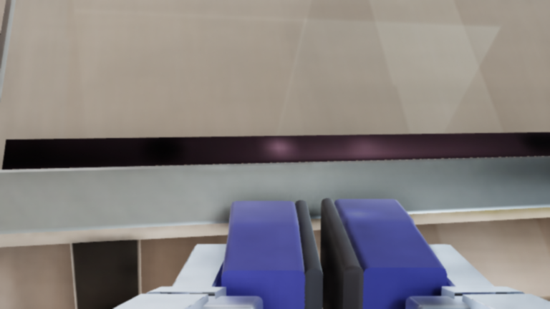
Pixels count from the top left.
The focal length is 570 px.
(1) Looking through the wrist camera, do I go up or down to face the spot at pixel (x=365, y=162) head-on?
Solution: up
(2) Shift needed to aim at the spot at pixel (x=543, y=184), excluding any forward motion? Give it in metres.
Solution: right: 0.049 m, up: 0.007 m
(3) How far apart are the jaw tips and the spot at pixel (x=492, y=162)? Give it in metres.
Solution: 0.045 m
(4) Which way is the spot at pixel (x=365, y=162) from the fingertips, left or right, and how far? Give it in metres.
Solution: right: 0.011 m
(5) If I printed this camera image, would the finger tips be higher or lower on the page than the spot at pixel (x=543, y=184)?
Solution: lower
